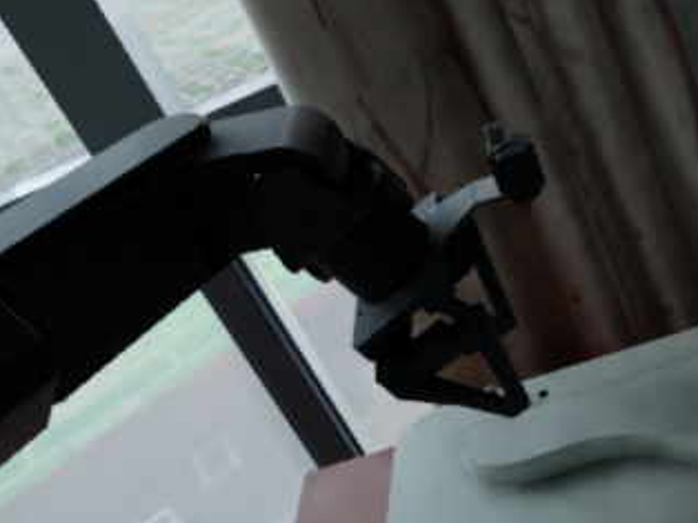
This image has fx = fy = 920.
Of the surface at (101, 199) and the surface at (432, 70), the more distant from the viewpoint is the surface at (432, 70).
The camera is separated from the surface at (414, 366) by 48.6 cm.
The camera is separated from the surface at (325, 85) by 75.9 cm.
The surface at (570, 30) appears at a camera distance of 75.4 cm.
The distance of the surface at (101, 199) from the surface at (392, 54) is about 36.7 cm.
The segment joining the surface at (530, 145) and the surface at (432, 70) has a length of 30.6 cm.
The camera depth at the surface at (530, 145) is 47.4 cm.
From the viewpoint of this photo, the surface at (392, 54) is 74.4 cm away.
